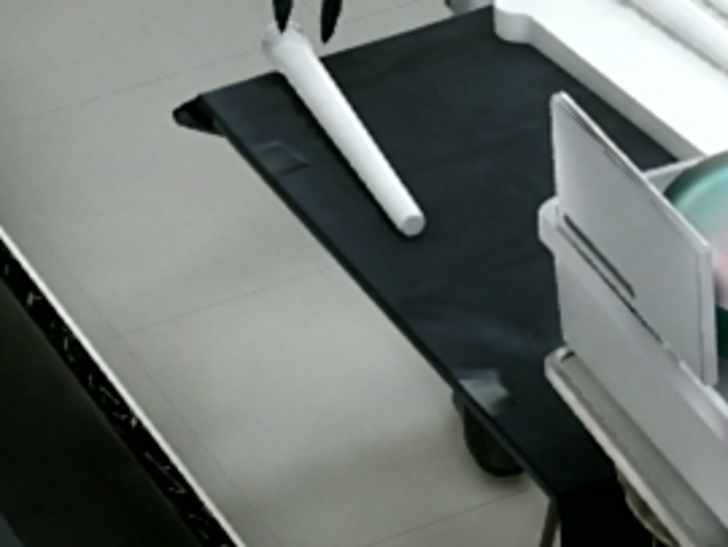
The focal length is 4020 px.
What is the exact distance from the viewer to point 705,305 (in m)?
3.54

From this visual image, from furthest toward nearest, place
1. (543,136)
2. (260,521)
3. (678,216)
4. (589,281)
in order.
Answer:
(260,521), (543,136), (589,281), (678,216)

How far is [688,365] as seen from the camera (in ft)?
11.84

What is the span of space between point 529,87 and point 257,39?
1684 millimetres

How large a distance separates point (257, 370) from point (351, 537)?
1.331 feet

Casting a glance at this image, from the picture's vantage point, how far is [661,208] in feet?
11.77

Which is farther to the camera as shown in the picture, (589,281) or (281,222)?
(281,222)

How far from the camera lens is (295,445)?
5351mm

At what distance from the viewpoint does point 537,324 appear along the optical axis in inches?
165.13

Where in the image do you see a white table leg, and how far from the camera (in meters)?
(330, 101), 4.530 meters

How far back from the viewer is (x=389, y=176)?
440.1cm

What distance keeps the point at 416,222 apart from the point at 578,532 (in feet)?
1.67

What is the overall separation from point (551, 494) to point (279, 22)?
2.774ft

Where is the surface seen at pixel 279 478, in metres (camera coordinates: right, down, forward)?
(-0.111, 0.269, 5.294)

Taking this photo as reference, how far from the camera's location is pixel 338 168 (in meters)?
4.48

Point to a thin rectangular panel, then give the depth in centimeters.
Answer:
[605,200], 371.6 centimeters

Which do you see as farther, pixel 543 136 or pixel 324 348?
pixel 324 348

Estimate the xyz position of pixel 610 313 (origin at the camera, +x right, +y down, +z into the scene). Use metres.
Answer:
(0.232, 0.038, 3.772)

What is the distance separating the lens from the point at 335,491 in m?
5.26
